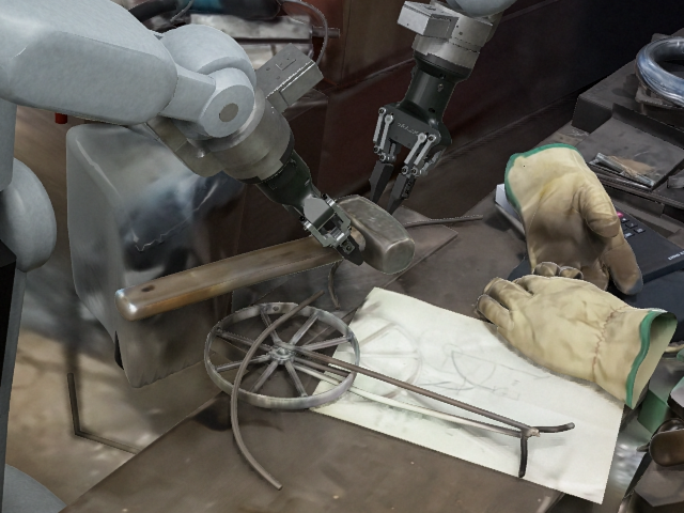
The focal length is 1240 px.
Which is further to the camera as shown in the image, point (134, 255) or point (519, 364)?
point (134, 255)

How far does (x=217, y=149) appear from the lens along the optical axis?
108.7 centimetres

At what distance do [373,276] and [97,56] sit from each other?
57.9cm

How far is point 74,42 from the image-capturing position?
0.889 m

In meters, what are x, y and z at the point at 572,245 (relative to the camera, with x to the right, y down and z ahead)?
(0.261, -0.013, 1.401)

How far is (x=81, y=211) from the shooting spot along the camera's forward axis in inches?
103.33

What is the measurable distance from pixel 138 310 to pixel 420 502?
12.32 inches

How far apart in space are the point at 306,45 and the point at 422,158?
4.169 feet

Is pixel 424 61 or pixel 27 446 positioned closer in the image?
pixel 424 61

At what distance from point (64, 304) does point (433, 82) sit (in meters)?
1.615

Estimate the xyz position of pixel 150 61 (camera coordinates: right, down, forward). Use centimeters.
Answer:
(-14.7, -14.9, 94.8)

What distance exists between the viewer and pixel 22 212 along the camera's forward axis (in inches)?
55.19

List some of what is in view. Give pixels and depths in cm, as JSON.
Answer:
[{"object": "hammer", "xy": [187, 289], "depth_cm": 116.8}, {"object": "beige glove", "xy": [573, 234], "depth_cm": 139.8}, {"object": "curved metal rod", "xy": [234, 407], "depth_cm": 118.1}, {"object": "metal wheel", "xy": [284, 357], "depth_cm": 125.3}]

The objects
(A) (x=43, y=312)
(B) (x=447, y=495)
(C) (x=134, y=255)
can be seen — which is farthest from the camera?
(A) (x=43, y=312)

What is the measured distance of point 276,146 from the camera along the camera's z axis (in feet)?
3.642

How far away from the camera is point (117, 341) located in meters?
2.621

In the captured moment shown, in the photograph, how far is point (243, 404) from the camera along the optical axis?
1211 millimetres

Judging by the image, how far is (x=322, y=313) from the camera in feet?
4.321
